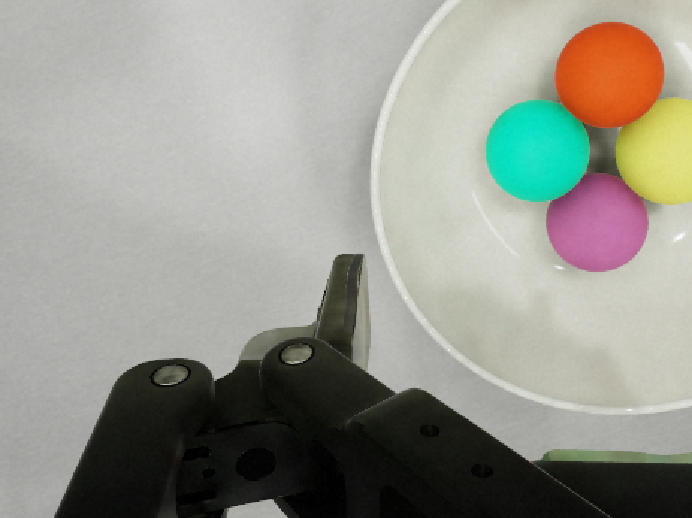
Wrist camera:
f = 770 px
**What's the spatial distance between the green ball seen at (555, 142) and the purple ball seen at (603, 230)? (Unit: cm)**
3.9 centimeters

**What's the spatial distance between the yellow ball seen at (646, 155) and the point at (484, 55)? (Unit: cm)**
7.1 centimeters

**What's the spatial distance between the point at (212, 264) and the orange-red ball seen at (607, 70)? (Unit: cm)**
19.8 centimeters

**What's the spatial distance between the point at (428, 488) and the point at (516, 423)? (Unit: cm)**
31.1 centimeters

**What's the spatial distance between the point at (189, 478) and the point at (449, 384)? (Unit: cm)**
27.5 centimeters

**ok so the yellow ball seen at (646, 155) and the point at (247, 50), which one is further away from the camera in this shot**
The point at (247, 50)

